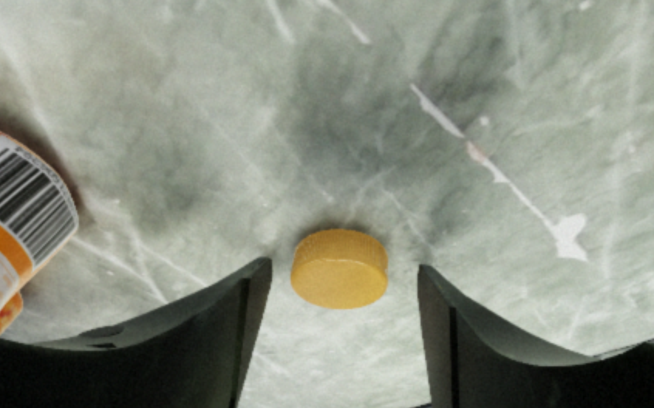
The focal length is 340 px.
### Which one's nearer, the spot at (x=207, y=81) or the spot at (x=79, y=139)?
The spot at (x=207, y=81) and the spot at (x=79, y=139) differ in depth, and the closer of them is the spot at (x=207, y=81).

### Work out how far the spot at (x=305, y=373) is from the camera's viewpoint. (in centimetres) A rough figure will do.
From the viewpoint of this photo, the spot at (x=305, y=373) is 25 cm away.

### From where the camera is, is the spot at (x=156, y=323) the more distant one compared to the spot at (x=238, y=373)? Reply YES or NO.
NO

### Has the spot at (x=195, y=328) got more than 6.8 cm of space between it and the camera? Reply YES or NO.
YES

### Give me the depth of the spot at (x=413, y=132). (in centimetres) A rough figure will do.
The spot at (x=413, y=132) lies at roughly 10 cm from the camera.

